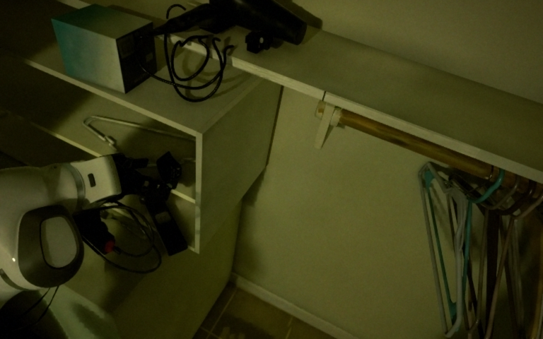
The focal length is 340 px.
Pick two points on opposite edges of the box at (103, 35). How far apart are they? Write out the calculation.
True size ≈ 15.0 cm
Opposite edges: (89, 82), (112, 9)
Size in pixels = √((112 − 89)² + (82 − 9)²) = 77 px
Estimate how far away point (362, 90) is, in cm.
62.3
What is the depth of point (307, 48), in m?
0.721
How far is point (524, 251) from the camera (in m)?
0.916
